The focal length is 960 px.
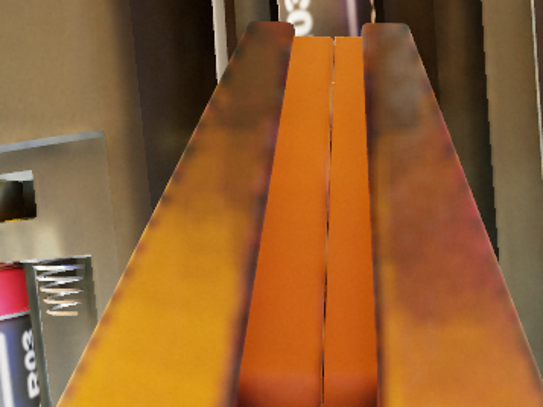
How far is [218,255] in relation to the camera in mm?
41

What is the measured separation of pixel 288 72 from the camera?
0.064 meters

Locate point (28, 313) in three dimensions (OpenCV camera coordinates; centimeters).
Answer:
(-3.1, 1.4, 12.3)

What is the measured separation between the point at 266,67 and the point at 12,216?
0.070 m

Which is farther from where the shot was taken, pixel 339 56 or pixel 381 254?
pixel 339 56

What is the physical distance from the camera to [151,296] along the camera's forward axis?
1.52 inches

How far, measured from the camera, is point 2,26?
112 mm

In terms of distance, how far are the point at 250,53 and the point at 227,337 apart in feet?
0.109

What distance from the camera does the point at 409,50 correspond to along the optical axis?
6.6cm

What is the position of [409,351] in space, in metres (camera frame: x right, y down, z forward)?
(0.005, 0.005, 0.035)

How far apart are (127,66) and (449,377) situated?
0.081 m

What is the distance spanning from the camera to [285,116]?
2.26 inches

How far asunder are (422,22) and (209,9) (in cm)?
2.9

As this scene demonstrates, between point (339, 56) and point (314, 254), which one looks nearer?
point (314, 254)

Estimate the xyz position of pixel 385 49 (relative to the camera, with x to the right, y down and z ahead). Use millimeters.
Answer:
(8, -11, 66)

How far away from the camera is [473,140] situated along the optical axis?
0.326 ft

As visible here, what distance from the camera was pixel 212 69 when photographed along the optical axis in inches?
4.59

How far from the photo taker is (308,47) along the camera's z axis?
0.069 m

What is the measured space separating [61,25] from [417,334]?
0.270 feet
